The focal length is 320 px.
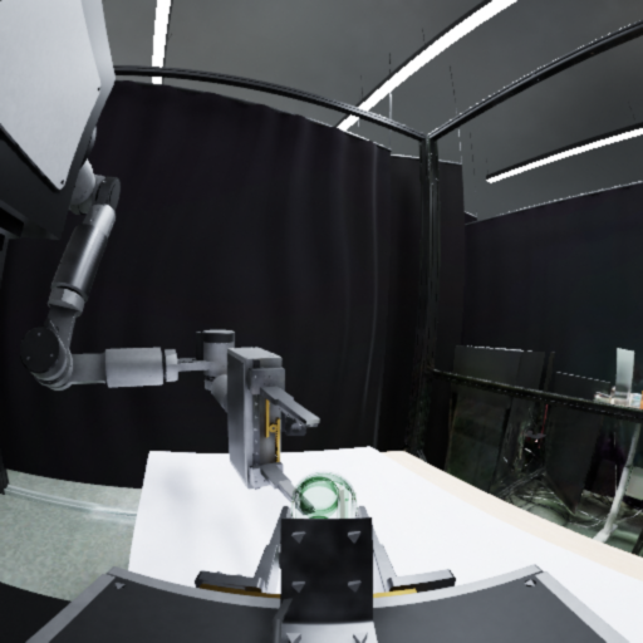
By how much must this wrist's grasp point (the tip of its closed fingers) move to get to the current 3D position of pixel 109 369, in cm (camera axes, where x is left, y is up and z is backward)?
(31.2, 5.4, -21.8)

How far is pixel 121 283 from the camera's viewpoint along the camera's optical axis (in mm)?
1182

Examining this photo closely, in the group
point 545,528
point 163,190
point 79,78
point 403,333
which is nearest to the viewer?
point 79,78

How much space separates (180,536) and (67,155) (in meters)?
0.44

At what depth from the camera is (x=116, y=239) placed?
1.15 metres

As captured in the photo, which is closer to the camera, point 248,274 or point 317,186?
point 248,274

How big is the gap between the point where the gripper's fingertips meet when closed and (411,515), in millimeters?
310

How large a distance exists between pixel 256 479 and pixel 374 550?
239 millimetres

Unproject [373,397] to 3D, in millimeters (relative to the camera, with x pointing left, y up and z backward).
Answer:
(-284, -413, -1715)

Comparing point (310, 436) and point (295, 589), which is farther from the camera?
point (310, 436)

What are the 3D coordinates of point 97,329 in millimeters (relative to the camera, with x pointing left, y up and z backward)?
(920, -33, -1109)

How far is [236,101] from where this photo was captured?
4.523ft

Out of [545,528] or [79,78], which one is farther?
[545,528]

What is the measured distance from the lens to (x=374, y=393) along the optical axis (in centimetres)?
172.1

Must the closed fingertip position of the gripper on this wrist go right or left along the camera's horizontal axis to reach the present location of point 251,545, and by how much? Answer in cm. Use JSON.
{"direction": "left", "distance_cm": 8.4}

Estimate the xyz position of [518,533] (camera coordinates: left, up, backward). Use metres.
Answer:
(-0.278, -0.299, -0.330)

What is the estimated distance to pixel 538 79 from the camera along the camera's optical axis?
888 millimetres

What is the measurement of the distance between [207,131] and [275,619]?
66.50 inches

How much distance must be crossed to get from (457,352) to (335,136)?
1403mm

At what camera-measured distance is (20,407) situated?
36.85 inches

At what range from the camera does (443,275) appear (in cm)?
180.2

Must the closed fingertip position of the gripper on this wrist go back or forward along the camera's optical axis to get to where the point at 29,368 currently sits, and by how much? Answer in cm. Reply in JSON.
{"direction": "forward", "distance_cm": 9.8}

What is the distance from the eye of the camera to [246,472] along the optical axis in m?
0.34

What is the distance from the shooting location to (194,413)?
1.29 meters

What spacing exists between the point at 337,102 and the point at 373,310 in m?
1.13

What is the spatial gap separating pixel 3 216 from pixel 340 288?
4.905 ft

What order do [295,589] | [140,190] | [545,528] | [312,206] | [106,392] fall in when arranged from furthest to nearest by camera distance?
[312,206]
[140,190]
[106,392]
[545,528]
[295,589]
